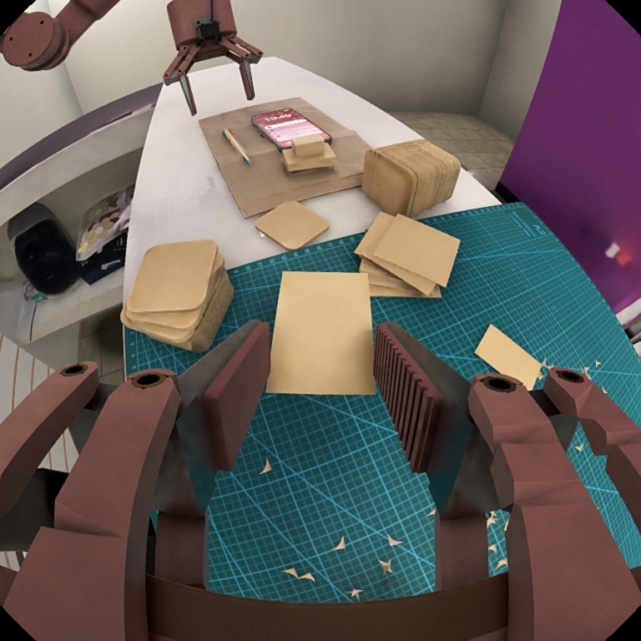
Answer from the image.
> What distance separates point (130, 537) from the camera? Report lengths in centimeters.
1.5 cm
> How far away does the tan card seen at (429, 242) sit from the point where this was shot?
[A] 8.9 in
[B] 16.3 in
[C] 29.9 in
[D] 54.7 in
A
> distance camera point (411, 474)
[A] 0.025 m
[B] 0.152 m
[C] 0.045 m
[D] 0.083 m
B
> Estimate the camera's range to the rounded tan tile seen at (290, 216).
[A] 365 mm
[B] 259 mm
B
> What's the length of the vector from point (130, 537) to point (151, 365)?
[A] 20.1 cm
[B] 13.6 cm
A
